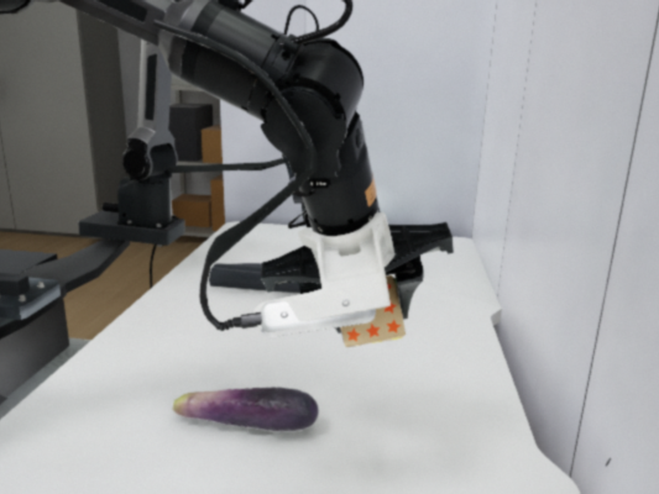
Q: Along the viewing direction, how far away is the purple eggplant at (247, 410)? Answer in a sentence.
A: The image puts the purple eggplant at (247, 410) at a depth of 55.3 centimeters.
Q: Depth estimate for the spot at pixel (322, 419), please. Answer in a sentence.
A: Looking through the camera, the spot at pixel (322, 419) is about 59.5 centimeters away.
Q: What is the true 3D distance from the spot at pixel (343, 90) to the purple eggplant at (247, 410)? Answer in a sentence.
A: The real-world distance between the spot at pixel (343, 90) and the purple eggplant at (247, 410) is approximately 35.6 centimeters.
